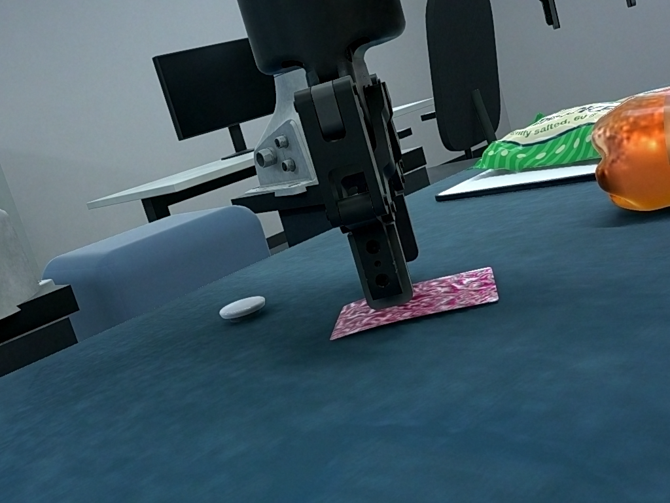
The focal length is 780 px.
[request] The green snack bag near (544, 143) vs the white disc near (255, 303): is the first one nearer the camera?
[reply] Nope
[request] Estimate the camera's range to the pink marbled card near (426, 295). (in m) Digits only.
[reply] 0.400
[request] Pick the nearer of pixel (551, 156) and pixel (370, 268).
[reply] pixel (370, 268)
[request] What's the camera depth reading for pixel (398, 309)? (in m) Digits only.
[reply] 0.391
